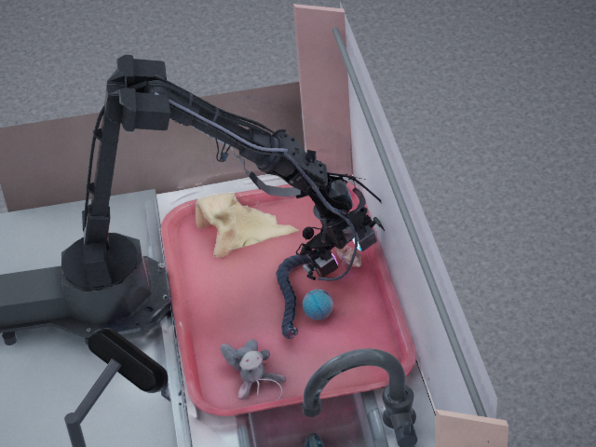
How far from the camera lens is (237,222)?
2.012m

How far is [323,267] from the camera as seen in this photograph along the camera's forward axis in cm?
191.4

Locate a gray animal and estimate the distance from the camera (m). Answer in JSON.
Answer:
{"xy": [247, 359], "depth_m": 1.791}

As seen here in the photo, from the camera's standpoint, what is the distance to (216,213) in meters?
2.000

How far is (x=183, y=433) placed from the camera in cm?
176.0

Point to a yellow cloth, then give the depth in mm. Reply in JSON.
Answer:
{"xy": [230, 215], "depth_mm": 2008}

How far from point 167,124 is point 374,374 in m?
0.433

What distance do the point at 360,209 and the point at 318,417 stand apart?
0.939ft

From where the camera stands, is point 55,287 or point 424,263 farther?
point 55,287

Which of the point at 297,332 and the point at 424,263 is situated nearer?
the point at 424,263

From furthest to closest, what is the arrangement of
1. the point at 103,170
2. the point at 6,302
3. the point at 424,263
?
the point at 6,302 > the point at 103,170 > the point at 424,263

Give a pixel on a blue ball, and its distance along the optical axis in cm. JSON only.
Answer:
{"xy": [320, 308], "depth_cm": 186.4}

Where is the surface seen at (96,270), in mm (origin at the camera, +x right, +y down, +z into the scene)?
(-261, 61, 1811)

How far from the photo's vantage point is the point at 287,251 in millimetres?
1989

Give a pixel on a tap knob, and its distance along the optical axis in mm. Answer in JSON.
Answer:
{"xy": [404, 438], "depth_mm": 1708}

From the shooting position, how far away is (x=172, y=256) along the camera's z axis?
1.977 metres

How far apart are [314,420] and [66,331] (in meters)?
0.354

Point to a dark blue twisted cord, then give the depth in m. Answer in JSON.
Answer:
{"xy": [283, 274], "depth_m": 1.936}

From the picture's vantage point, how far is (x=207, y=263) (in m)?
1.983

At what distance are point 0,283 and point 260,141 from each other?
1.390ft

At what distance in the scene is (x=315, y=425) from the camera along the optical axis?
184.4 centimetres

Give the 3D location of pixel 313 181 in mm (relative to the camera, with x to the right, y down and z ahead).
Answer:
(20, -54, 1797)
